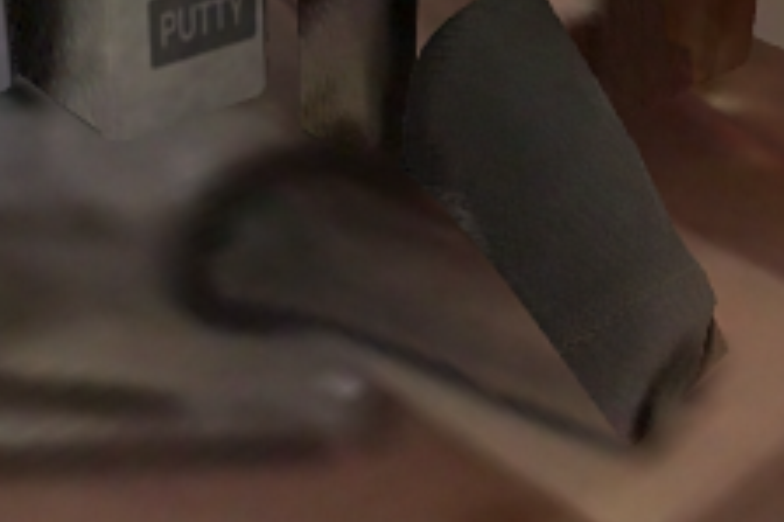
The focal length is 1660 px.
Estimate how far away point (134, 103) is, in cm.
134.6
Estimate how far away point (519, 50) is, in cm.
95.3
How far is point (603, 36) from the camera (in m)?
1.377
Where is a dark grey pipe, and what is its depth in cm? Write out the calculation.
Pixel: (558, 194)
Opposite edges: (490, 259), (643, 167)
Span in pixels = sqrt((643 - 490)^2 + (259 - 167)^2) = 179 px
True span ≈ 10.6 cm
Distance = focal length * true span / span in pixels = 1660 * 10.6 / 179 = 98.3 cm
